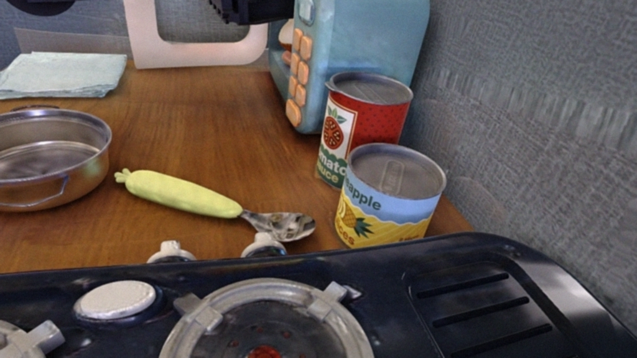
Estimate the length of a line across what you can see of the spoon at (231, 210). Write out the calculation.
Actual size: about 15.0 cm
Edge pixels: (116, 178), (311, 233)
Size in pixels = sqrt((311 - 116)^2 + (233 - 178)^2) = 203 px
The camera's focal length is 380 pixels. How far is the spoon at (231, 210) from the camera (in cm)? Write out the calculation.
Depth = focal length * actual size / size in pixels = 380 * 15.0 / 203 = 28.1 cm
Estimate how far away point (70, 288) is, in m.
0.159
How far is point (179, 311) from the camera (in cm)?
15.6
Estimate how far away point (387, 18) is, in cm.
32.3
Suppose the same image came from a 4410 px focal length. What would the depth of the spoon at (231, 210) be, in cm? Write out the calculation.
Depth = focal length * actual size / size in pixels = 4410 * 15.0 / 203 = 325.9 cm
